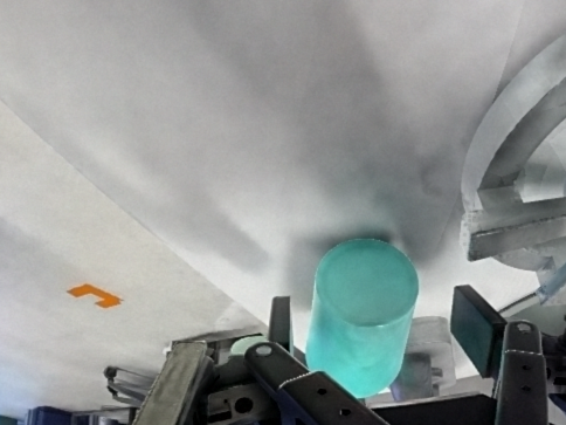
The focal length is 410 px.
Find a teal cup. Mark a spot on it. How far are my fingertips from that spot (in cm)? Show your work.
Where the fingertips would meet: pixel (370, 306), depth ≈ 16.9 cm
Teal cup: pixel (353, 354), depth ≈ 15.2 cm
Ahead = object depth − fingertip depth = 15.2 − 16.9 = -1.7 cm
Right of the fingertips ≈ -0.9 cm
Down from the fingertips ≈ 1.6 cm
Distance = √(ahead² + right² + down²) = √((-1.7)² + (-0.9)² + 1.6²) = 2.5 cm
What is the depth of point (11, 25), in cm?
7.2
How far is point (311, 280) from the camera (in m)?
0.19
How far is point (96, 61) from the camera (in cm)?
8.5
